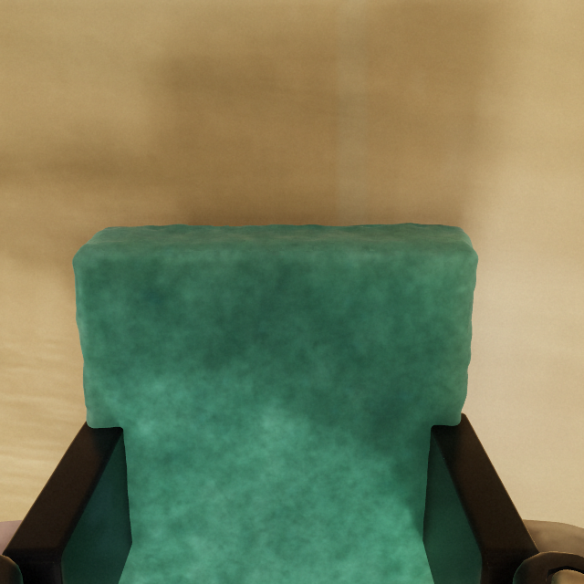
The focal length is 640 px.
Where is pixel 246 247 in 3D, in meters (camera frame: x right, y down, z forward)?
(-0.007, -0.007, 0.096)

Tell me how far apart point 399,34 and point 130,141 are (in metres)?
0.060

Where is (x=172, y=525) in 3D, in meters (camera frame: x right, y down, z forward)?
(-0.020, 0.039, 0.107)

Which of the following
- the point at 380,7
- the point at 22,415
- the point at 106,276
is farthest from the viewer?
the point at 22,415

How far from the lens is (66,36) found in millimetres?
130

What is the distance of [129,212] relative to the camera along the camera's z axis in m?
0.141

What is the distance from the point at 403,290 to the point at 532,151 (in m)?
0.061

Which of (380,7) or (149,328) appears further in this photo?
(380,7)

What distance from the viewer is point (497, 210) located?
0.465ft

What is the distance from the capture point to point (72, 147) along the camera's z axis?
13.7 cm

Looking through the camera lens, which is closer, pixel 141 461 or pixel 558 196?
pixel 141 461

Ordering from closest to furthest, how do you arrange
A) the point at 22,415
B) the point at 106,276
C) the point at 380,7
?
the point at 106,276 < the point at 380,7 < the point at 22,415

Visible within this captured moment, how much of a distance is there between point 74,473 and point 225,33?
0.089m

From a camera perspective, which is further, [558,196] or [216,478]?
[558,196]

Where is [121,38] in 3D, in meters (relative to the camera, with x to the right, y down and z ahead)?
(-0.034, -0.051, 0.130)

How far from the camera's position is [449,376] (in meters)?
0.101

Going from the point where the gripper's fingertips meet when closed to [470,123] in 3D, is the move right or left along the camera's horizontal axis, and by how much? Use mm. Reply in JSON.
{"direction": "right", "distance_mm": 40}

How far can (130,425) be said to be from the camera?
0.102 metres

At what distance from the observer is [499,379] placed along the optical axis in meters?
0.154

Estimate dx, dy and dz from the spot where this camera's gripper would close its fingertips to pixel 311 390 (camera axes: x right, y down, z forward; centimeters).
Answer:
(0.6, -1.3, -1.4)

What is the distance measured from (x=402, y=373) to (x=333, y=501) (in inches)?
0.98

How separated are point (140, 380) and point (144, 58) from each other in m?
0.069

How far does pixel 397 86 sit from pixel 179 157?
4.8cm

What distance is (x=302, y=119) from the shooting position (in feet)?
0.444

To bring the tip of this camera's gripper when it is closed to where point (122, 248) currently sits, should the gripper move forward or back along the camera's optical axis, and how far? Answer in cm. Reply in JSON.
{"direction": "back", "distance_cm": 1.9}

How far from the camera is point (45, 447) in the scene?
15.9cm

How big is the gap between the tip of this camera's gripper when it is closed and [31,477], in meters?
0.081
